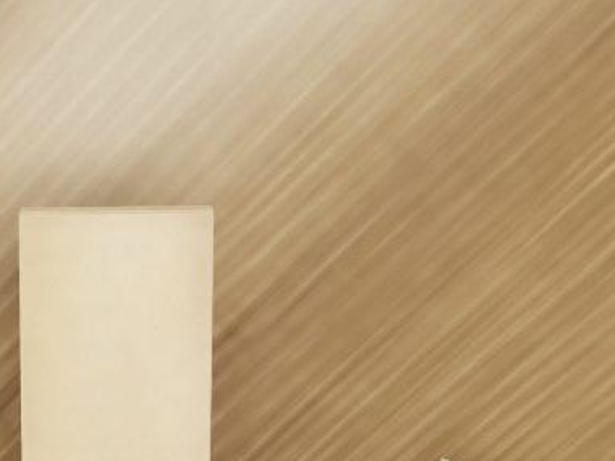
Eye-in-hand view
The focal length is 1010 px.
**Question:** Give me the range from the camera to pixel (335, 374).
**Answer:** Somewhere near 22 centimeters.

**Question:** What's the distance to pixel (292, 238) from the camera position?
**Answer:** I'd estimate 21 centimeters.

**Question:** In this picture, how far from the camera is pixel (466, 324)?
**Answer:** Estimated at 22 centimeters.

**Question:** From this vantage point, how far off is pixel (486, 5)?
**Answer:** 21 centimeters, roughly.

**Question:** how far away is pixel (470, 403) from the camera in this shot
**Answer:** Estimated at 23 centimeters.

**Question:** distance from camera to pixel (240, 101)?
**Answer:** 20 centimeters, roughly.

